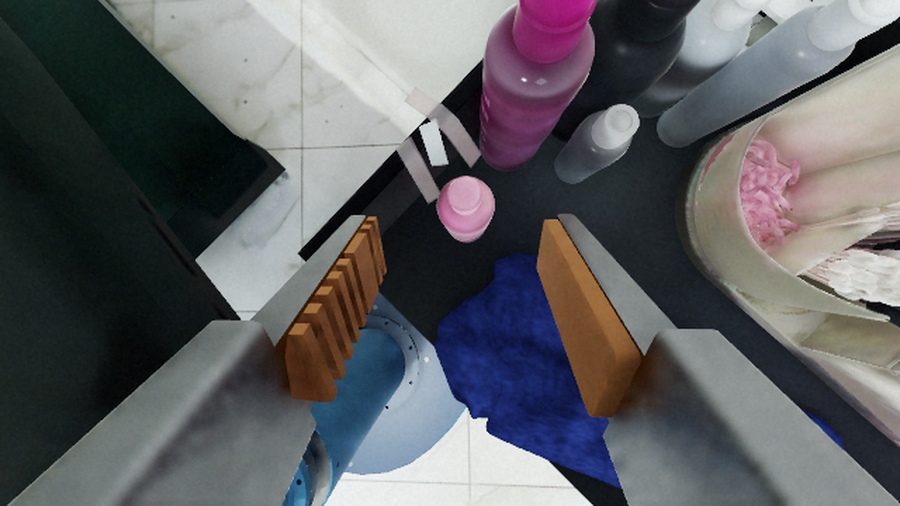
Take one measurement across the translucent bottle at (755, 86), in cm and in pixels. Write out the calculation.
Physical span ≈ 3.4 cm
Edges: (734, 57), (767, 103)
Apparent span = √((767 − 734)² + (103 − 57)²) = 57 px
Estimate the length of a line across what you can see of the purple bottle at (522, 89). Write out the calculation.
Physical span ≈ 4.6 cm
Edges: (482, 78), (569, 103)
Apparent span = √((569 − 482)² + (103 − 78)²) = 91 px
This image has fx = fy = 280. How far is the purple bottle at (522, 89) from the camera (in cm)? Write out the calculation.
Depth = focal length × physical span ÷ apparent span = 280 × 4.6 ÷ 91 = 14.2 cm
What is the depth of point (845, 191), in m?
0.167
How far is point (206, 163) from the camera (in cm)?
78.7
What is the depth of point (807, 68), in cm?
14.3
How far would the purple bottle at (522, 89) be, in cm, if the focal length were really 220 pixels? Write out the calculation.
Depth = focal length × physical span ÷ apparent span = 220 × 4.6 ÷ 91 = 11.1 cm
